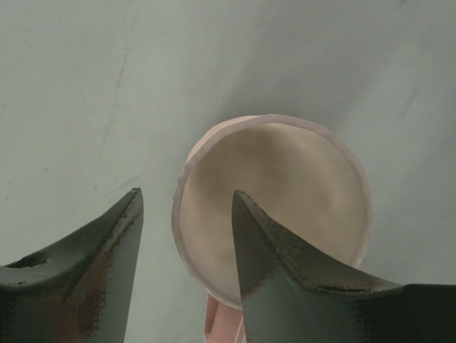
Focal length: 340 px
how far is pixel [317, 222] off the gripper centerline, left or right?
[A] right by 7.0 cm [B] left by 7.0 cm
A
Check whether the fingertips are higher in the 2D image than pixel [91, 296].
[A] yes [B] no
A
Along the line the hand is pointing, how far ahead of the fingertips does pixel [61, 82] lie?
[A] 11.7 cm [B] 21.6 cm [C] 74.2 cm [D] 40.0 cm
A
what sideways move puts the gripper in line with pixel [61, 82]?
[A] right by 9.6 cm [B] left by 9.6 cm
B
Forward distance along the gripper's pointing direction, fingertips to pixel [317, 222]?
0.9 cm
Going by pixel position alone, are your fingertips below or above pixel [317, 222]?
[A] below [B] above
B
